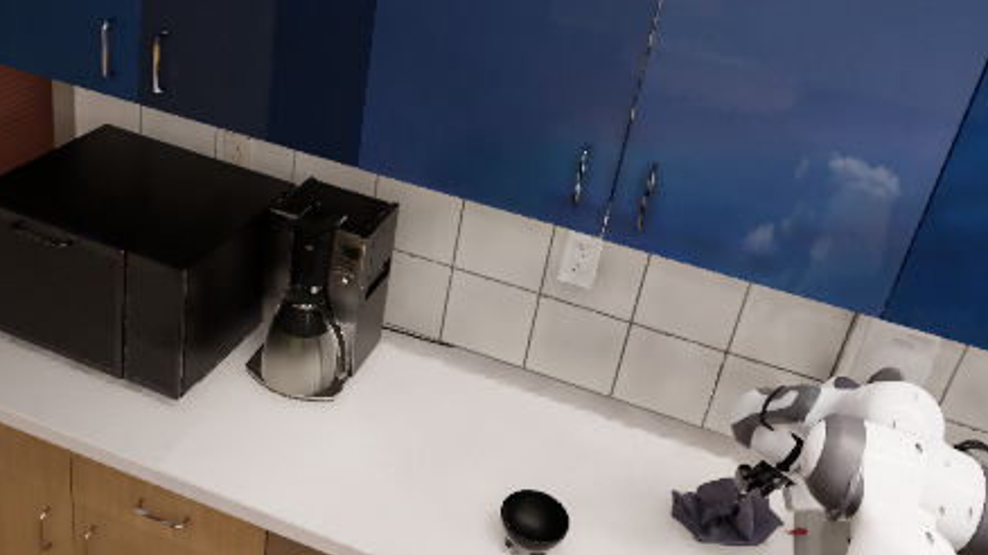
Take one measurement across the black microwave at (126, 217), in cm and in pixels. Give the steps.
Real span ≈ 52.0 cm
Edge pixels: (80, 363), (152, 138)
Span in pixels = √((152 − 80)² + (363 − 138)²) = 236 px
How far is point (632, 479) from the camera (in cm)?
183.2
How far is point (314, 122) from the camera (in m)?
1.602
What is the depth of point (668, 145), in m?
1.411
